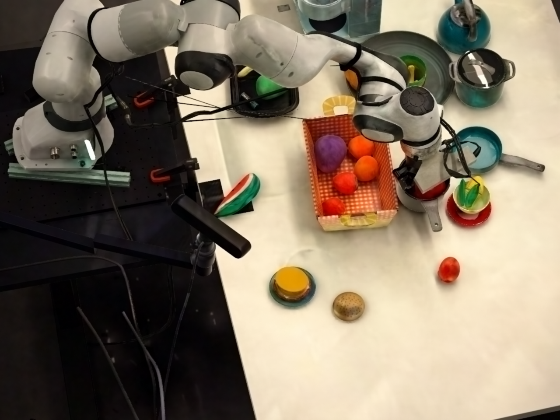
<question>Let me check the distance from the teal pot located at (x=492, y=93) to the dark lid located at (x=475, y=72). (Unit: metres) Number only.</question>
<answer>0.06</answer>
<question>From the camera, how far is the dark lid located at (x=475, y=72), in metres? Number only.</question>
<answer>4.55</answer>
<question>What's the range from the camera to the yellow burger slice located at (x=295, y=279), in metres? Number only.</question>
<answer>4.33</answer>
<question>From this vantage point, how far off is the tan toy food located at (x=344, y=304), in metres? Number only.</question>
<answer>4.33</answer>
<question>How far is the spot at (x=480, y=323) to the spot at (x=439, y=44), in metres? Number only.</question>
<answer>0.71</answer>
